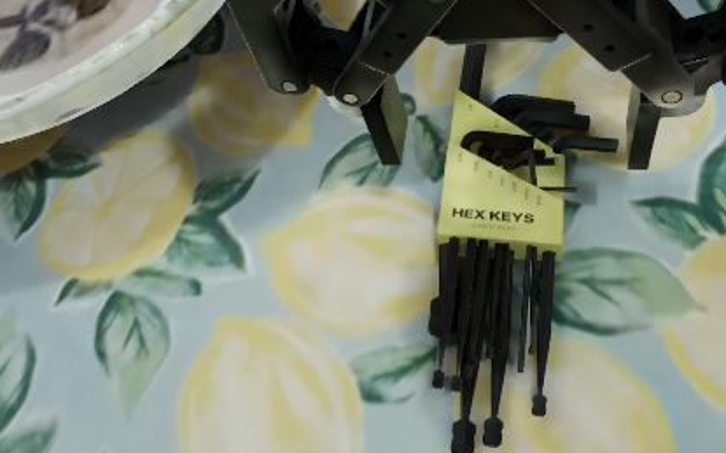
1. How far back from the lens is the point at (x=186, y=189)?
The estimated depth of the point at (x=186, y=189) from the camera is 32.4 cm.
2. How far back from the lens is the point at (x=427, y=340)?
The estimated depth of the point at (x=427, y=340) from the camera is 26.2 cm.
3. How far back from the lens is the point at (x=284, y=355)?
The estimated depth of the point at (x=284, y=355) from the camera is 27.2 cm.
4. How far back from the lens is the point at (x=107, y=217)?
The estimated depth of the point at (x=107, y=217) from the camera is 32.7 cm.
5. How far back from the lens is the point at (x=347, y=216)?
The estimated depth of the point at (x=347, y=216) from the camera is 29.7 cm.
